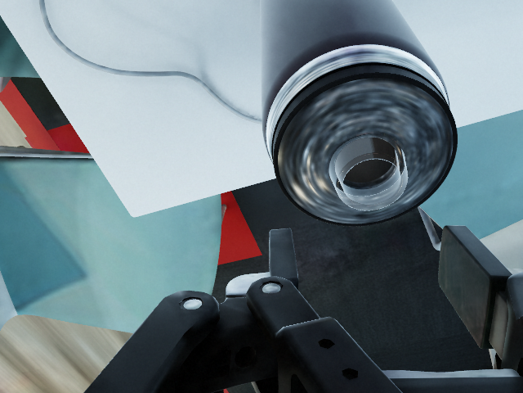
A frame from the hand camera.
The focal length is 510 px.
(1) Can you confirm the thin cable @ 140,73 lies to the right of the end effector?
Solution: No
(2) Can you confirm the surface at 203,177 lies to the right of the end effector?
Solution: No
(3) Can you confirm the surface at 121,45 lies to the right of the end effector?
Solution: No
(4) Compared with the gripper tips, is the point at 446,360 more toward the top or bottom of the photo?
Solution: Bottom
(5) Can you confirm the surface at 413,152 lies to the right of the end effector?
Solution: Yes
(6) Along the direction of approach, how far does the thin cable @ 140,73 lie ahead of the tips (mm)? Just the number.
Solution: 235
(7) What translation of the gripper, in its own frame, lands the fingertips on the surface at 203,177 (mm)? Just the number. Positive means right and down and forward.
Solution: [-89, 74, 314]
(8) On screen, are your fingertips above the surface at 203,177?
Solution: No
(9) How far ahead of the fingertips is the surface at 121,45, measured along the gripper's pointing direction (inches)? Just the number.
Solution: 10.7
